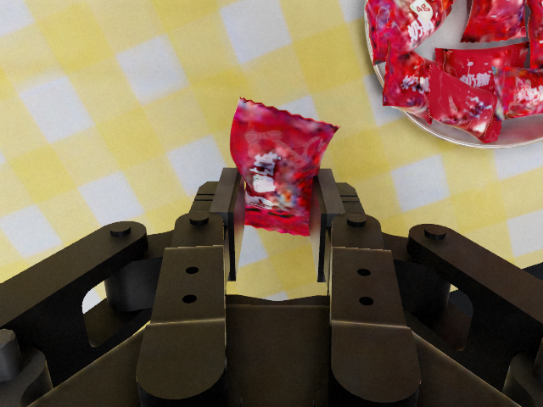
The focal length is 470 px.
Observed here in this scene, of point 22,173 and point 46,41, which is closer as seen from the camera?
point 46,41

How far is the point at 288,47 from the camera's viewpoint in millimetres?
229

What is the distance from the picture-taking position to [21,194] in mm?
263

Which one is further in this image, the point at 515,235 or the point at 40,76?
the point at 515,235

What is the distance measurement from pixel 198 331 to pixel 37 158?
220 millimetres

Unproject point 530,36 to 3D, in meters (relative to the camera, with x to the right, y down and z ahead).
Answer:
(0.118, -0.076, 0.216)

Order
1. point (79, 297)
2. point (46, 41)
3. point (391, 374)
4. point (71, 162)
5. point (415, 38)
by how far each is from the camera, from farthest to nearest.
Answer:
point (71, 162) > point (46, 41) > point (415, 38) > point (79, 297) > point (391, 374)

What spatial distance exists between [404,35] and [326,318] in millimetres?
154

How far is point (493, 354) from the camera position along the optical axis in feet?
0.32

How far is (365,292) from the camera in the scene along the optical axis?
8.4 cm

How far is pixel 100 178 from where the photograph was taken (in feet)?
0.85

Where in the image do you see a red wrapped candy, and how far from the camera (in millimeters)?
(259,149), 144 millimeters

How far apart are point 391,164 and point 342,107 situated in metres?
0.04

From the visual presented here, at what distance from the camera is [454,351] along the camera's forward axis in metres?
0.11

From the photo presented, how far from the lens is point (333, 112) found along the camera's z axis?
0.24m

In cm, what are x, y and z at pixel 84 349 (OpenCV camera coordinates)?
(-4.0, 3.2, 10.2)

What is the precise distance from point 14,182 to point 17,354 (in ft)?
0.68

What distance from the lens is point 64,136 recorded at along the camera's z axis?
248mm
